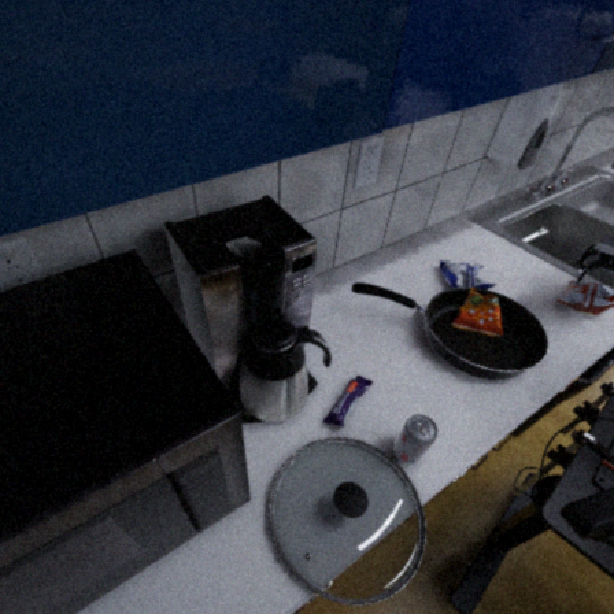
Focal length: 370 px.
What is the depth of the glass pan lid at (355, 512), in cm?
66.5
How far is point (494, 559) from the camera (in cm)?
129.9
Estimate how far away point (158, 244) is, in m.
0.761
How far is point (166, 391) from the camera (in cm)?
46.2
